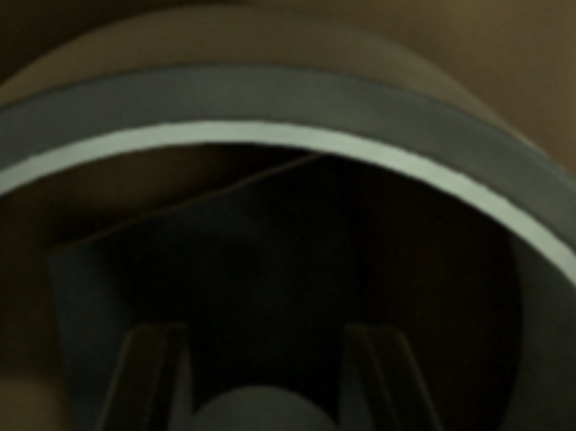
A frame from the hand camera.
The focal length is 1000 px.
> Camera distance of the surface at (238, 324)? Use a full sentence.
Judging by eye, the surface at (238, 324) is 0.128m from the camera.
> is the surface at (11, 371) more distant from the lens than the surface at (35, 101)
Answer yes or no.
Yes.
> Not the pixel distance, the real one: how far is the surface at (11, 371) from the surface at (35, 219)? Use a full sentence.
Measured point to point, the surface at (11, 371) and the surface at (35, 219) are 0.022m apart.
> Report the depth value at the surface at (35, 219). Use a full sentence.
The surface at (35, 219) sits 0.127m from the camera.
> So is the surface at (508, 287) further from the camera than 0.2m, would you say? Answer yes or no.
No.
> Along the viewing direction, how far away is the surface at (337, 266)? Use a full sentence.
The distance from the camera to the surface at (337, 266) comes out to 0.127m.
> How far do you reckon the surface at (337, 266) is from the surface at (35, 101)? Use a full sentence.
A string stretched from the surface at (337, 266) to the surface at (35, 101) would measure 0.061m.
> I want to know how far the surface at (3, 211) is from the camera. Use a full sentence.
The estimated depth of the surface at (3, 211) from the camera is 0.126m.
